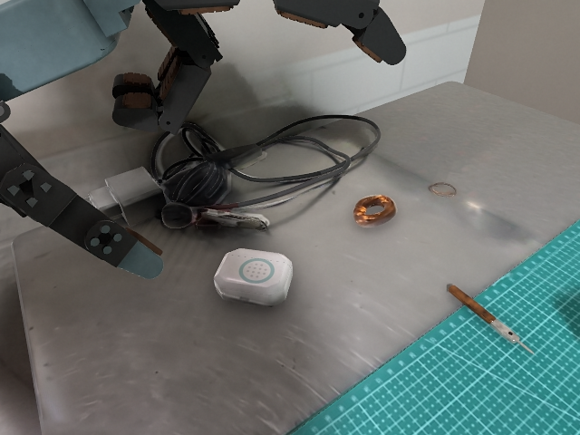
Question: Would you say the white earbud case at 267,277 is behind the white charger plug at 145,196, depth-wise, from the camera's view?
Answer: No.

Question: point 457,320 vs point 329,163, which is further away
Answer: Point 329,163.

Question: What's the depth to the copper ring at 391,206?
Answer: 35.3 cm.

